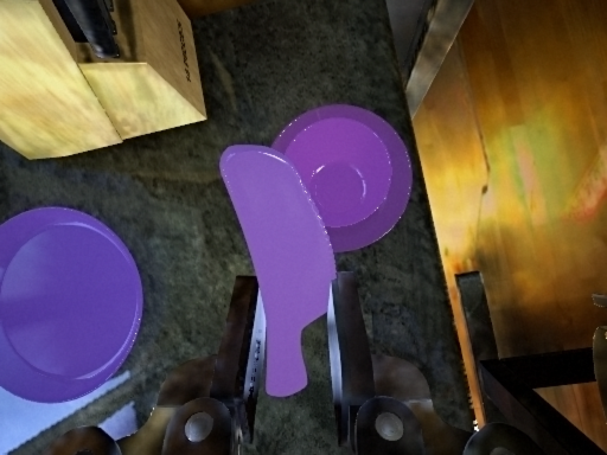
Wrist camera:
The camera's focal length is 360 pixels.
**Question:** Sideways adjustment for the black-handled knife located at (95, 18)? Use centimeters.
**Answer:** left by 11.2

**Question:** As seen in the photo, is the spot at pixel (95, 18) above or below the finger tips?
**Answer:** above

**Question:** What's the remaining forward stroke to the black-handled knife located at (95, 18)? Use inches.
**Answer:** 5.8

